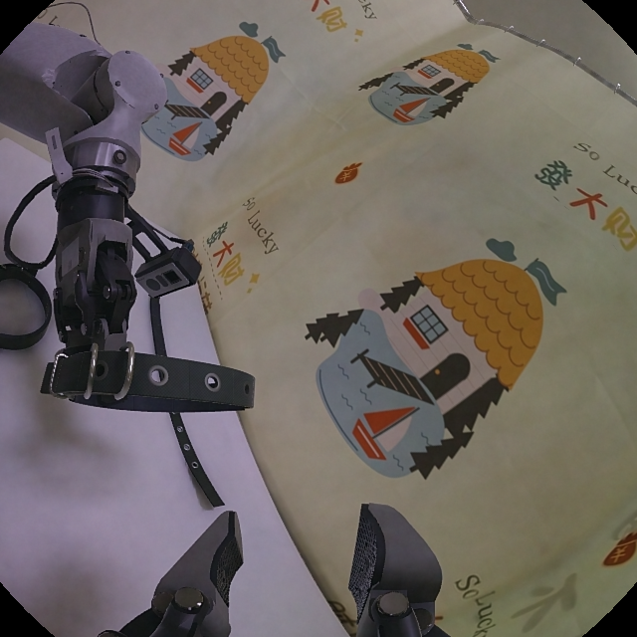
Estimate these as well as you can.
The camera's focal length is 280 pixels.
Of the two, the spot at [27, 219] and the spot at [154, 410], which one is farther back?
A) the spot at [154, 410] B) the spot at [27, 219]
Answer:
B)
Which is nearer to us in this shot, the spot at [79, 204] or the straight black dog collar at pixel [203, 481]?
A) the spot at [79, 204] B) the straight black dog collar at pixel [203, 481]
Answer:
A)
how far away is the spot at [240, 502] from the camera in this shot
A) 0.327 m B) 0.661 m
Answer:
A)
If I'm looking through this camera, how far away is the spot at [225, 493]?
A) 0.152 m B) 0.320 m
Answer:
B)
